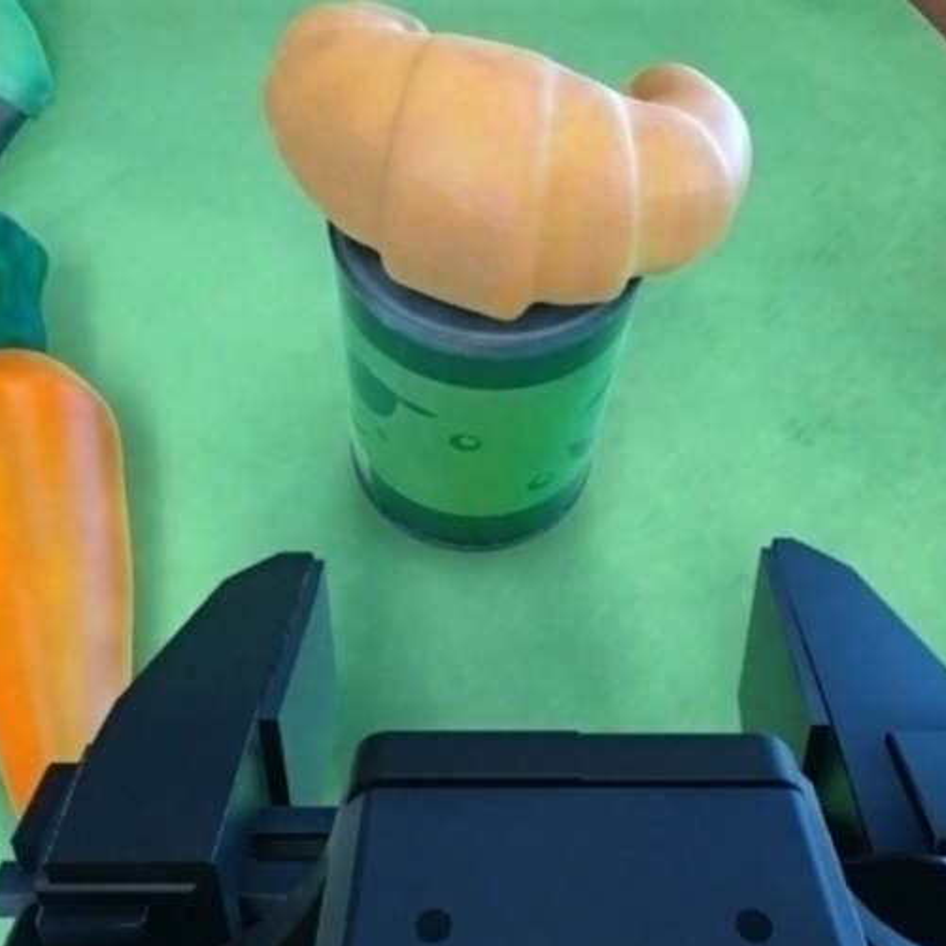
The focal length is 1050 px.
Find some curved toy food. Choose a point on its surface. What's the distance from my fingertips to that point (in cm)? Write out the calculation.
Where the fingertips would meet: at (537, 609), depth ≈ 13.3 cm
Curved toy food: at (454, 165), depth ≈ 11.5 cm
Ahead = object depth - fingertip depth = 11.5 - 13.3 = -1.8 cm
Right of the fingertips ≈ -1.0 cm
Down from the fingertips ≈ -5.0 cm
Straight-line distance = √(ahead² + right² + down²) = √((-1.8)² + (-1.0)² + (-5.0)²) = 5.4 cm
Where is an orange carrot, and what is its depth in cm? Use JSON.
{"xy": [27, 641], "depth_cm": 15.1}
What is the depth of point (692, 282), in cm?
22.0
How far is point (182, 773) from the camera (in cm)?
9.1
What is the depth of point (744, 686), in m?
0.131
